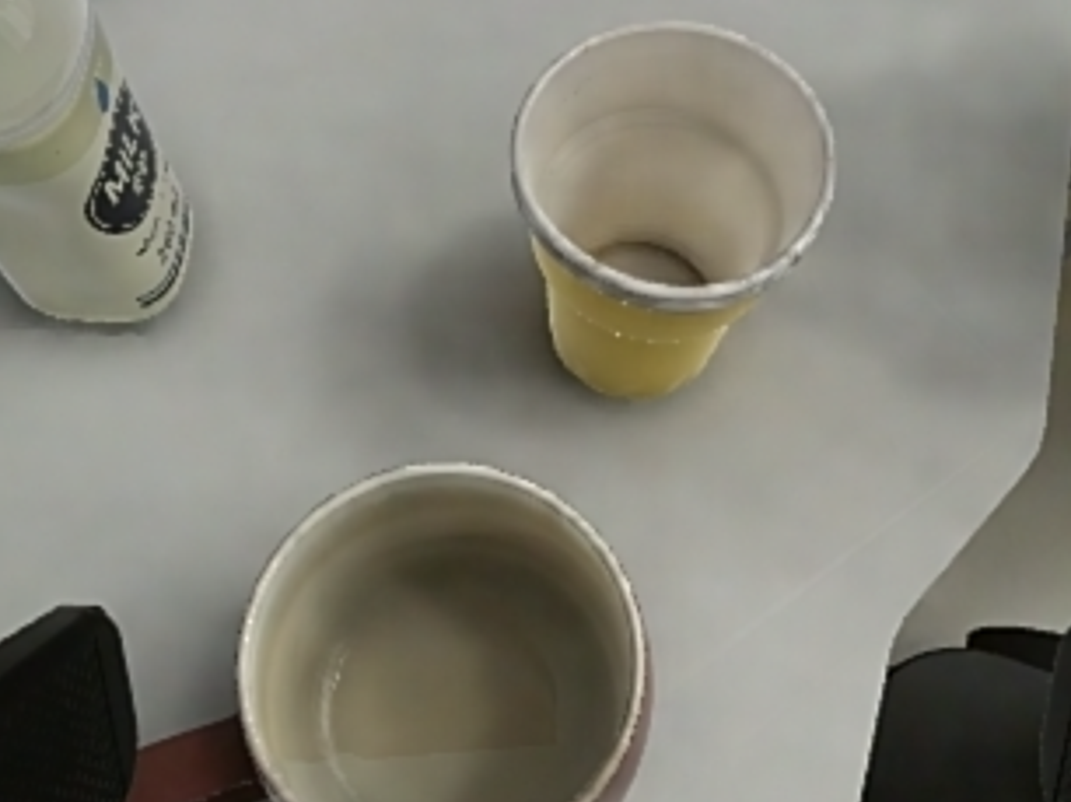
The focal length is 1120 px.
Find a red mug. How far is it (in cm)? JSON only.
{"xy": [509, 674], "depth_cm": 29.5}
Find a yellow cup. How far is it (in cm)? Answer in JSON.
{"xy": [698, 183], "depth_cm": 30.4}
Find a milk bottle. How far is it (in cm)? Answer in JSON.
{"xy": [43, 180], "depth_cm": 25.8}
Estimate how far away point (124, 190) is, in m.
0.28
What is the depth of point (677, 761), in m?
0.29
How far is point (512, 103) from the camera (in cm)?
36.1
